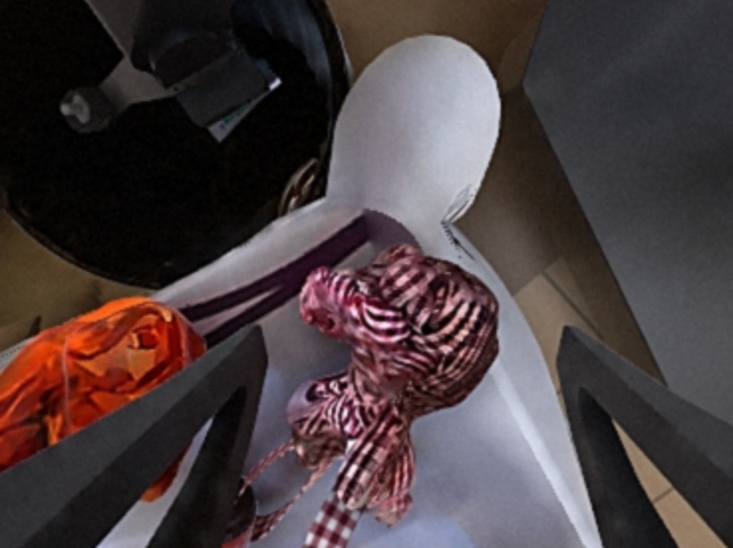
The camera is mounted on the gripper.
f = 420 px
how much to move the arm left or right and up or down so it lines up with the surface at (189, 106)
(in centimeters) Just the number. Count right and up as positive. -> [-17.3, 0.2]
What lateral offset separates the surface at (265, 159) from the gripper's fingertips? (in centimeters) Just the number. Positive means right. -> -17.2
Estimate how much forward motion is left before the fingertips draw even with the surface at (265, 159). (in centimeters) Just the number. -> 38.8
